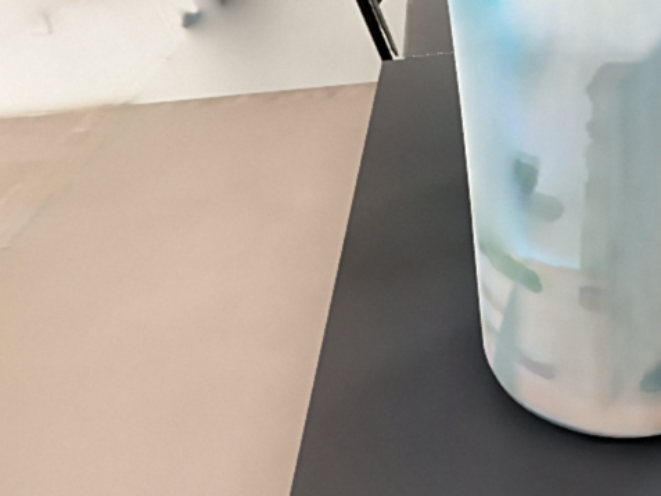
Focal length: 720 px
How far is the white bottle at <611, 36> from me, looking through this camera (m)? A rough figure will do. 0.09
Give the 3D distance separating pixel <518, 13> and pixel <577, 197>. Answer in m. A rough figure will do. 0.03
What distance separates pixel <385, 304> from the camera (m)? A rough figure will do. 0.19
